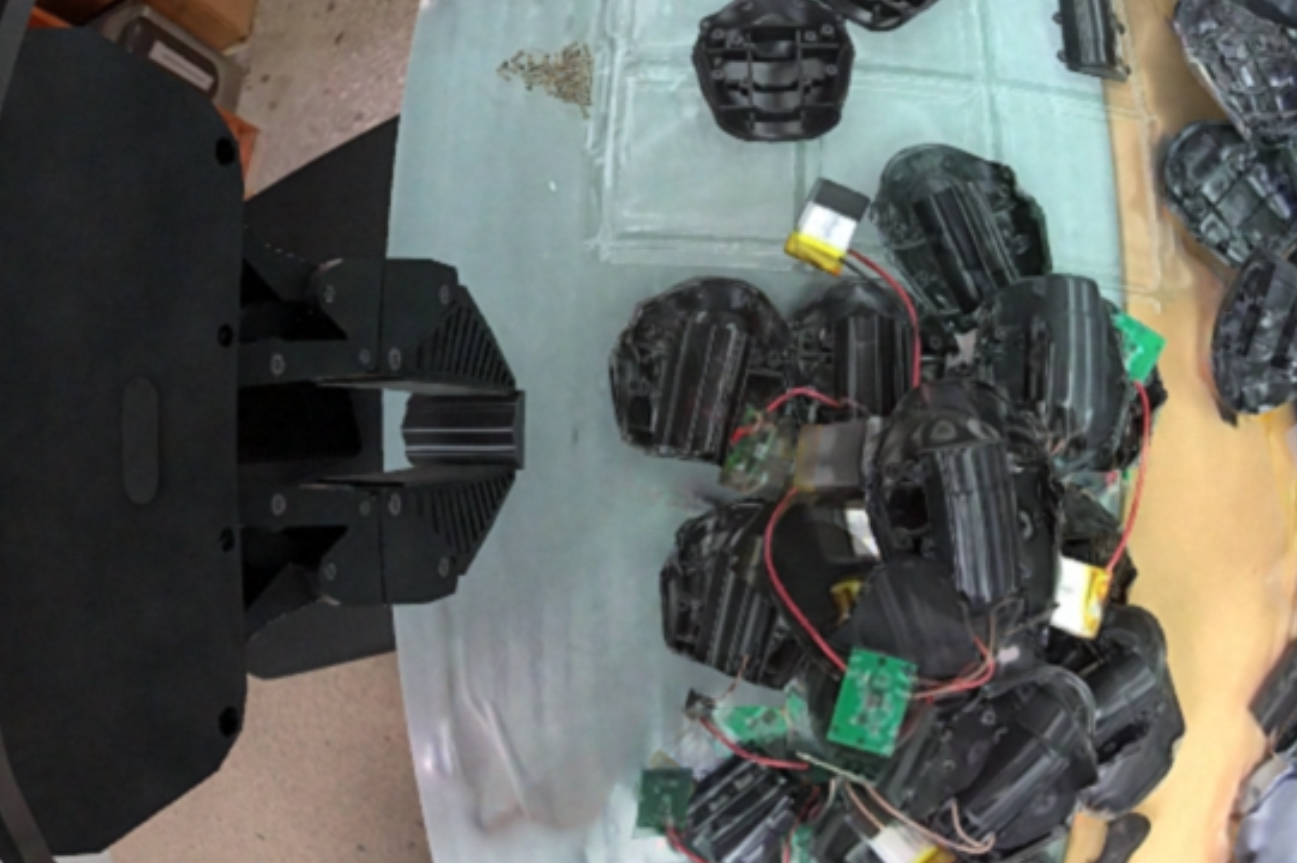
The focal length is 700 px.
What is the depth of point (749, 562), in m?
0.207
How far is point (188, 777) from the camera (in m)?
0.058
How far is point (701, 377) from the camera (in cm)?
20.7
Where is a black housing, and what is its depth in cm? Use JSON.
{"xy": [1267, 94], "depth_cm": 18.0}
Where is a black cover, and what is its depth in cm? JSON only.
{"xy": [451, 432], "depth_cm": 19.6}
